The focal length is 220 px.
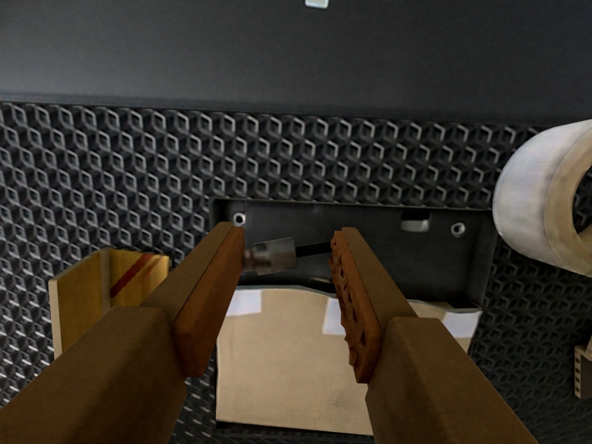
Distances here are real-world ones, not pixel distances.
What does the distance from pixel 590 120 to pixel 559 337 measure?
0.304 ft

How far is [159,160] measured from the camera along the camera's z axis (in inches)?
3.36

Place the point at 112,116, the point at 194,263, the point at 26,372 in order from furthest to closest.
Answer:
the point at 26,372 > the point at 112,116 > the point at 194,263

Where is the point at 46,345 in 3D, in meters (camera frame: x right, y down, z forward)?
(-0.115, 0.057, 0.101)

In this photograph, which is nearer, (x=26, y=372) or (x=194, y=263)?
(x=194, y=263)

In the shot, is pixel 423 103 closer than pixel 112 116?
No

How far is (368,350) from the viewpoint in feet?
0.108

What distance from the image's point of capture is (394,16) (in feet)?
0.353

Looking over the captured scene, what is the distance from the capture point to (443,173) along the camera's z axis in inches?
3.37

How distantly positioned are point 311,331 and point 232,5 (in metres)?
0.160

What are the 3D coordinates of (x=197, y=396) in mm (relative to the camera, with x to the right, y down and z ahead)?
(-48, 84, 106)

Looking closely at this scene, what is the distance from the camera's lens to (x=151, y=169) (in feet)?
0.283

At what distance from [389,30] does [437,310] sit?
134 mm

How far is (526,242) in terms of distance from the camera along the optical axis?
80mm

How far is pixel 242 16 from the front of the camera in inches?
4.26

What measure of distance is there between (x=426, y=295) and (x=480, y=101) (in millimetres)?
103

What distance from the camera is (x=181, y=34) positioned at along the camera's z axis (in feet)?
0.360
